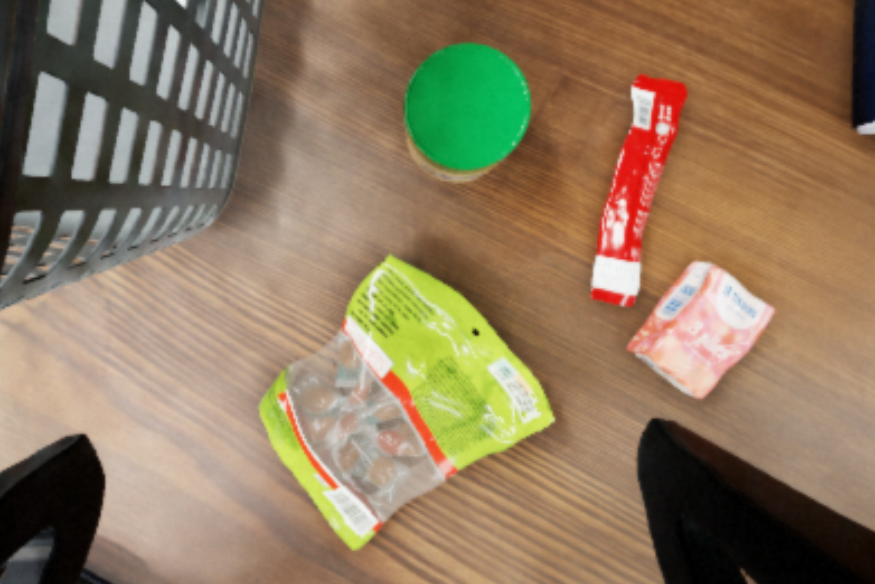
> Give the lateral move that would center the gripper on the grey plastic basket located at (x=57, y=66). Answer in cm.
left 8.0 cm
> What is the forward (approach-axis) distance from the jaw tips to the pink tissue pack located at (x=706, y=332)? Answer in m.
0.207 m
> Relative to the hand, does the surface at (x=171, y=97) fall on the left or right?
left
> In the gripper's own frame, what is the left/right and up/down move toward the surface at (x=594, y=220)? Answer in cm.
right 14.8 cm, then down 5.7 cm
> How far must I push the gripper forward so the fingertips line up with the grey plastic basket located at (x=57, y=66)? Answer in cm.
7.3 cm
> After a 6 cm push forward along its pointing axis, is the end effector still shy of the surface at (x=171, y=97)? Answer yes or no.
yes
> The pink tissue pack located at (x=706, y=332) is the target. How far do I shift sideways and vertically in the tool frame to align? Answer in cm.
right 20.4 cm, then down 10.9 cm
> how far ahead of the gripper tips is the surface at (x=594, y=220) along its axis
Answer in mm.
261 mm
